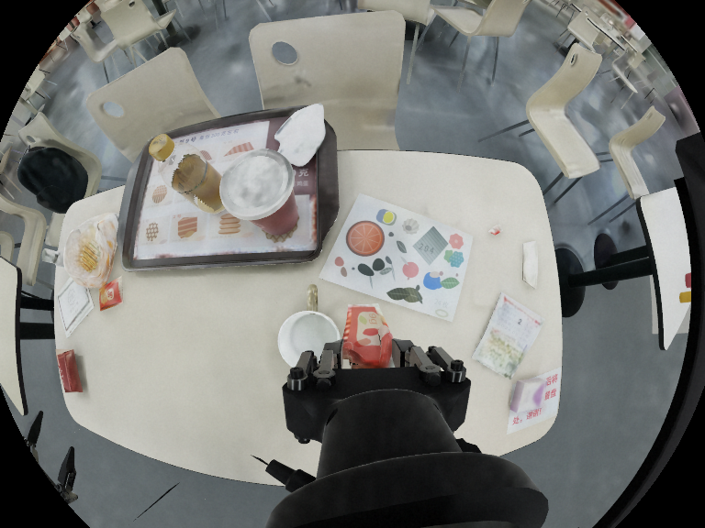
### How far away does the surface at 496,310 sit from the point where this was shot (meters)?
0.374 meters

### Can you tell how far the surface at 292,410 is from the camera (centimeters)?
10.2 centimeters

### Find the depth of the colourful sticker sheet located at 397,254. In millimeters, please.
386 millimeters

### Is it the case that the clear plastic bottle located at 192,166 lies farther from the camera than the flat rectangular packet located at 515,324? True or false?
false

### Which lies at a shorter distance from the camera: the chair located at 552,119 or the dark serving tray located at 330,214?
the dark serving tray

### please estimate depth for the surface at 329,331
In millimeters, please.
360 millimeters

